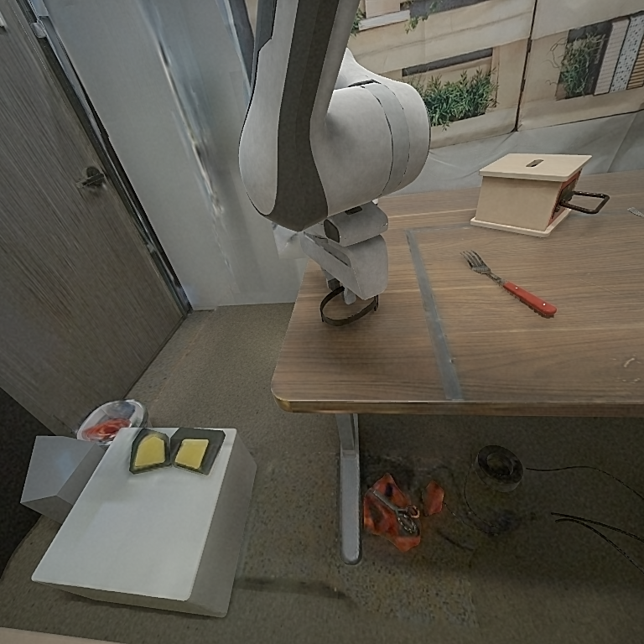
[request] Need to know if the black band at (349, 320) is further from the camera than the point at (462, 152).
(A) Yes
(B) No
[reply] B
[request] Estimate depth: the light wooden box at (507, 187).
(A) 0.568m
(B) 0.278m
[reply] A
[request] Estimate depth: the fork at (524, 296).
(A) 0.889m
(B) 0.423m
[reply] B
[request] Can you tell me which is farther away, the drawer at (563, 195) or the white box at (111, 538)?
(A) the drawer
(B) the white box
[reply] B
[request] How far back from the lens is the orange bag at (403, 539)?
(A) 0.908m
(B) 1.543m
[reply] A
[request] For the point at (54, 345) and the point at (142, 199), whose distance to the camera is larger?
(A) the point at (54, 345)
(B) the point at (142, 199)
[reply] B
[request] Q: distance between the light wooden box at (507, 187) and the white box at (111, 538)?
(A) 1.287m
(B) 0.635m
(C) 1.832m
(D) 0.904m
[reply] A
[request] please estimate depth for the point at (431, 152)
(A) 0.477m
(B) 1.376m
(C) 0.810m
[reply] C
